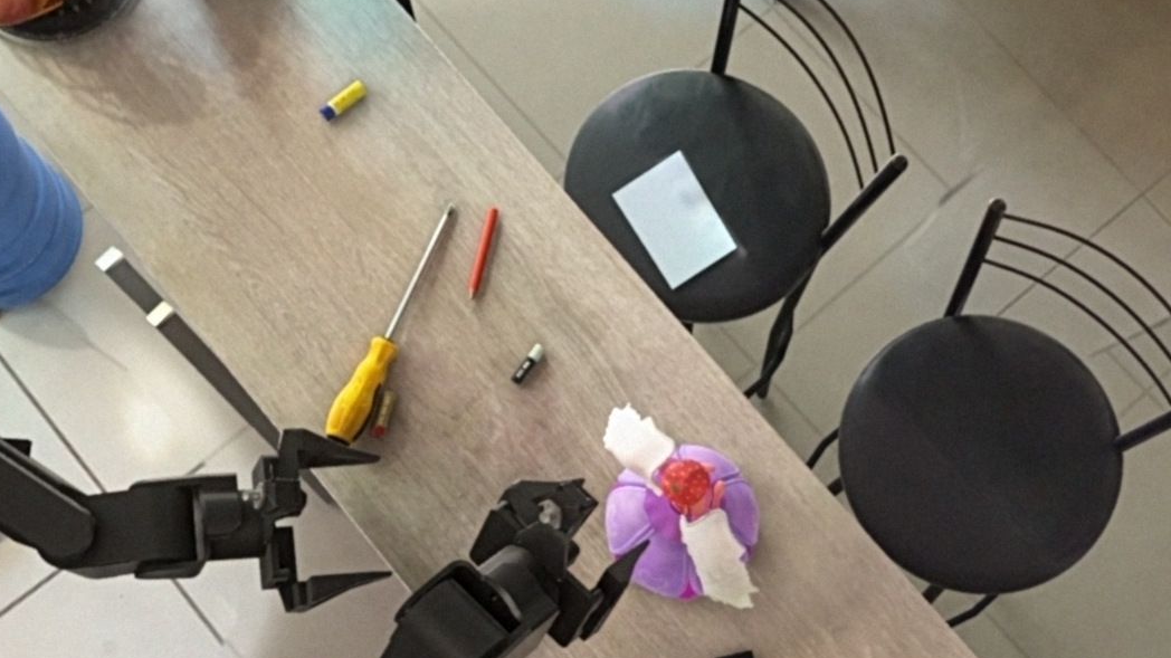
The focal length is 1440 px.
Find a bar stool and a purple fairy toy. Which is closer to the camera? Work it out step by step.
Bar stool: pixel (991, 421), depth ≈ 169.9 cm
Purple fairy toy: pixel (713, 512), depth ≈ 116.5 cm
Comparison: 116.5 < 169.9
Closer: purple fairy toy
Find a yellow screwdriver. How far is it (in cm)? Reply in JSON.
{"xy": [344, 409], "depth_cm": 132.5}
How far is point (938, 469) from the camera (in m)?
1.686
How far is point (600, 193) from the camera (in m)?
1.742
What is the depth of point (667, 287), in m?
1.722
